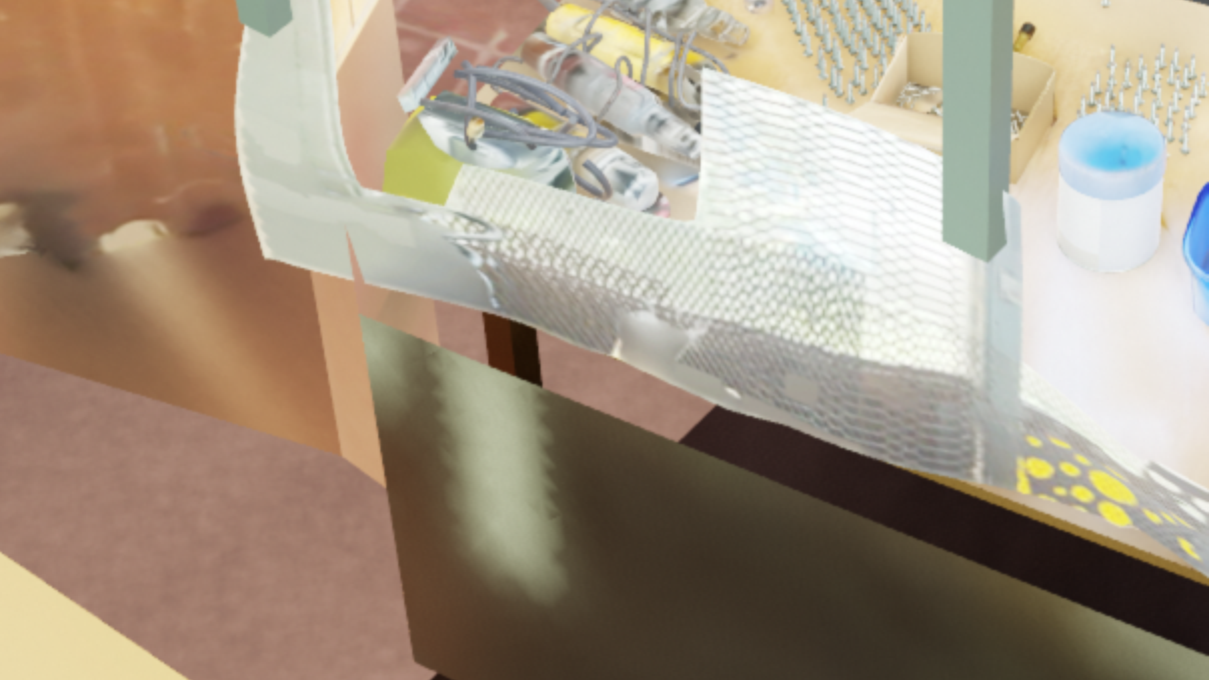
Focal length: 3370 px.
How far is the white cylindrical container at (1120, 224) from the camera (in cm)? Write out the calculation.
Actual span ≈ 12.8 cm
Opposite edges: (1057, 221), (1160, 227)
Span in the image = √((1160 − 1057)² + (227 − 221)²) = 103 px
Depth = focal length × actual span / span in the image = 3370 × 12.8 / 103 = 418.8 cm
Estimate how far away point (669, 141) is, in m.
4.383
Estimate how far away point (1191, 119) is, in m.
4.439
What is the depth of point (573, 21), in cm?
454.8
